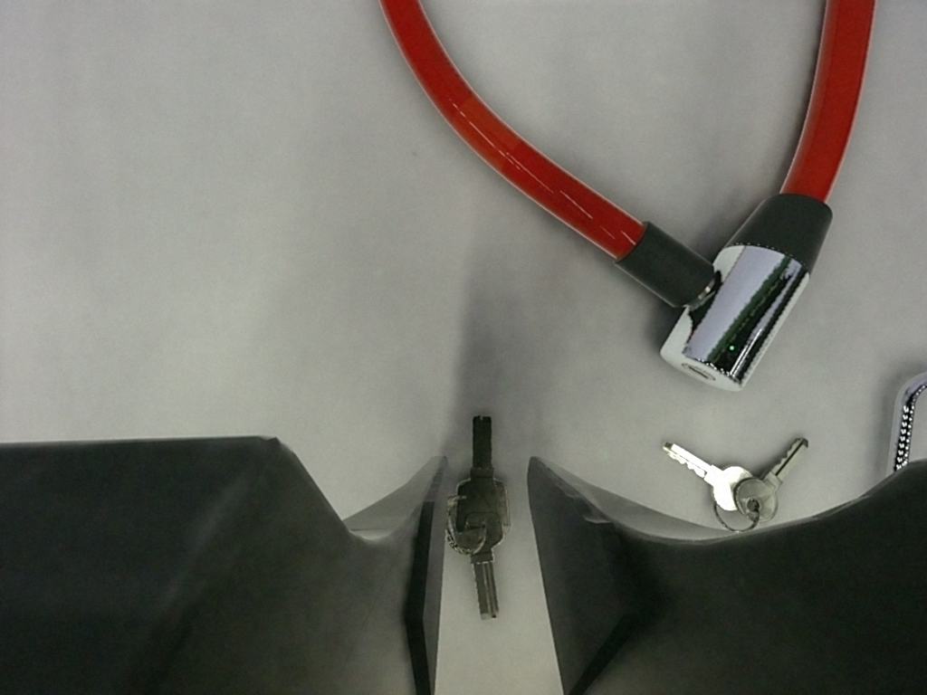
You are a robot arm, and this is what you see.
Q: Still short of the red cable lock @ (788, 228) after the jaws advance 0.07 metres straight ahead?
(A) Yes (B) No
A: B
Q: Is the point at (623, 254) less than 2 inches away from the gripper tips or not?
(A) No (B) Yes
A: A
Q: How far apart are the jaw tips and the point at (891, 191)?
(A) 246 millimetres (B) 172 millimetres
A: B
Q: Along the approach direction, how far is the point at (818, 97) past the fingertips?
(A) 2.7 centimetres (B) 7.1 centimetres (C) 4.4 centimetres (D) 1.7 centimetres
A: B
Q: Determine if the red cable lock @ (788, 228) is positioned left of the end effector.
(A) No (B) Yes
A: A
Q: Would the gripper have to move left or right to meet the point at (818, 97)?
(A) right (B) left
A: A
